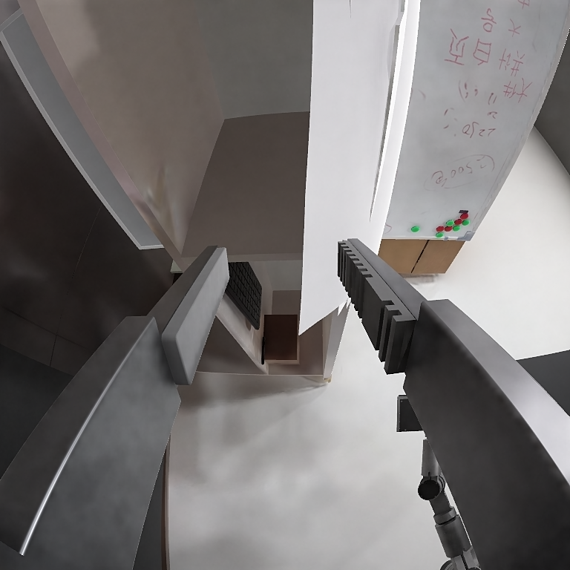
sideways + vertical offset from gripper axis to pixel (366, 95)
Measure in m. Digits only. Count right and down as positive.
[0.030, -0.060]
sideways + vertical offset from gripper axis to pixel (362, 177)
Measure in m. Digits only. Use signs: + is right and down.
[0.039, -0.027]
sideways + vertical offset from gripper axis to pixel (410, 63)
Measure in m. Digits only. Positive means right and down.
[0.060, -0.087]
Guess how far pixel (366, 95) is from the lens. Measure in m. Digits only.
0.088
